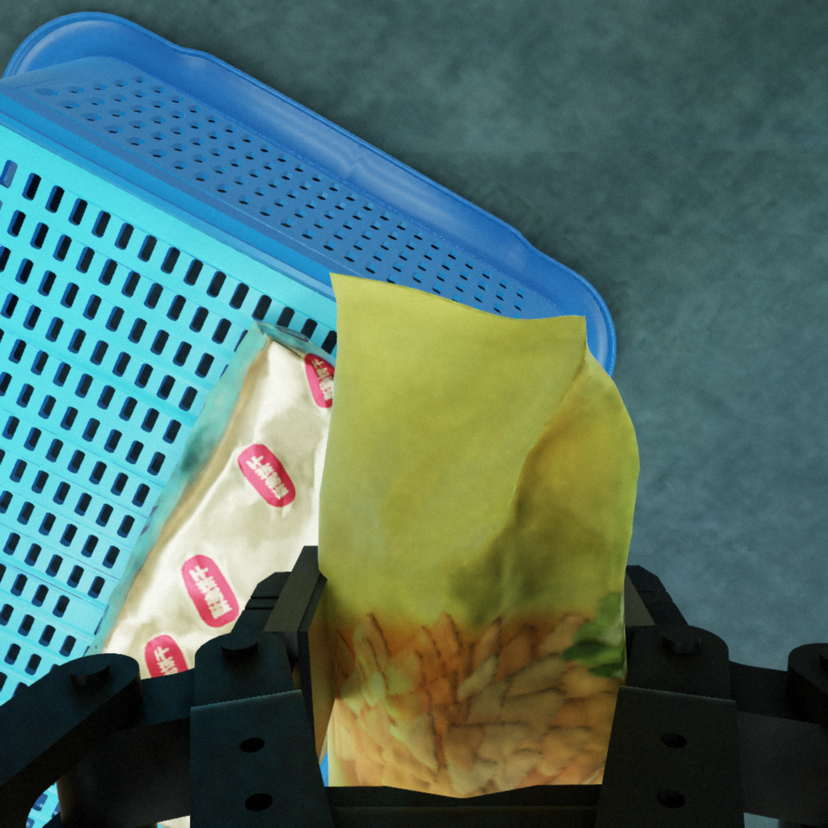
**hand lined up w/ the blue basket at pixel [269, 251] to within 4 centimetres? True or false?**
False.

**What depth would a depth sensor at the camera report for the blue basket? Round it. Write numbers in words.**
Twenty-five centimetres.

